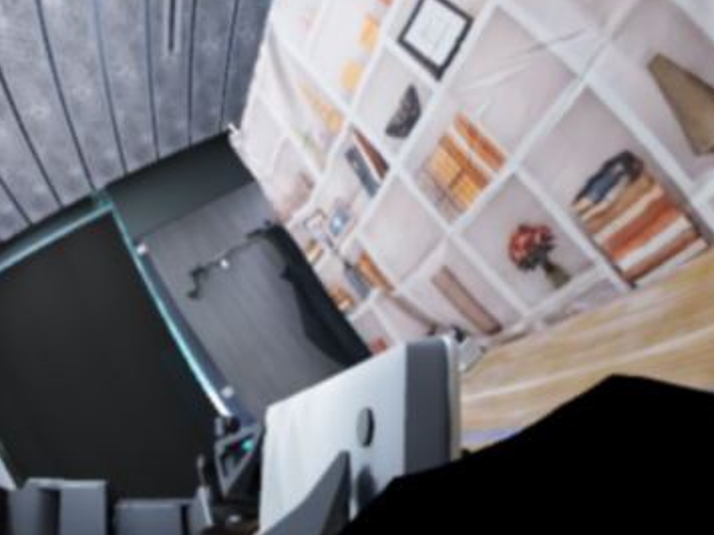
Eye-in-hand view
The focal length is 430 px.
Distance between the spot at pixel (95, 13) and the spot at pixel (238, 385) please
(in m)

1.67 m

Find the distance between the spot at pixel (433, 447) and the camera. (in m)

0.10 m

Which has more distance from the camera: the spot at pixel (182, 453) or the spot at pixel (95, 13)?

The spot at pixel (182, 453)

Say how far the spot at pixel (182, 453) is from the spot at pixel (123, 17). (in m)

1.80 m

Please compute the straight-line distance between the spot at pixel (268, 340) and the spot at pixel (228, 475). (in m)

1.68 m

I want to know how far the spot at pixel (228, 475) is from the camera. (in m)

0.39 m

